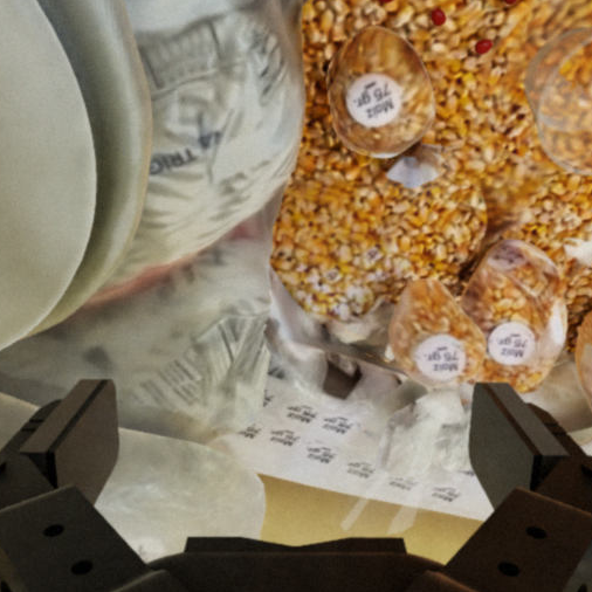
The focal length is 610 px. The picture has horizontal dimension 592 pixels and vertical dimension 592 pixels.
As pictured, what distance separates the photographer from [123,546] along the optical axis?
0.075 metres

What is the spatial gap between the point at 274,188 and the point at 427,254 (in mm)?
204

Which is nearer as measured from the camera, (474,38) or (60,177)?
(60,177)

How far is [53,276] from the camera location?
168mm

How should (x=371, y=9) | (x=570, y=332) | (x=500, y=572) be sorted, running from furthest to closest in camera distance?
(x=570, y=332) → (x=371, y=9) → (x=500, y=572)

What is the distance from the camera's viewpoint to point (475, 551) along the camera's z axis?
7.5 centimetres

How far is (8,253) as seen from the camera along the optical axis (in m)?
0.164

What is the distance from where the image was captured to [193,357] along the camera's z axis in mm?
309

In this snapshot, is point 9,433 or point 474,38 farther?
point 474,38

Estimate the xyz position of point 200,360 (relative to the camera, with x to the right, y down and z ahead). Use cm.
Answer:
(-4.9, 3.3, 31.4)

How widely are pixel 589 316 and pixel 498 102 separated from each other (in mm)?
183

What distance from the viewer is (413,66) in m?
0.340

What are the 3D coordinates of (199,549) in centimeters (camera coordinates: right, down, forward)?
(-1.3, 3.5, 8.6)

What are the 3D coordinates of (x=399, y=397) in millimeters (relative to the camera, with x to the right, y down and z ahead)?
(72, 71, 427)

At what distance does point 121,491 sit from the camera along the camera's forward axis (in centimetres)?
25.9

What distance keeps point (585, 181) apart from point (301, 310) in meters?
0.221

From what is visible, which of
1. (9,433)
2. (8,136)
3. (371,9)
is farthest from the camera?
(371,9)

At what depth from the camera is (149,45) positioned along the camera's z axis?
19.6cm

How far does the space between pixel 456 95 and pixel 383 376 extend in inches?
7.55

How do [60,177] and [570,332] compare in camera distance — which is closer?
[60,177]

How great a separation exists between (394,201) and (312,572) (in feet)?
1.202

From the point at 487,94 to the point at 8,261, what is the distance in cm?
30.8

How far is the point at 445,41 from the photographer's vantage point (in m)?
0.353
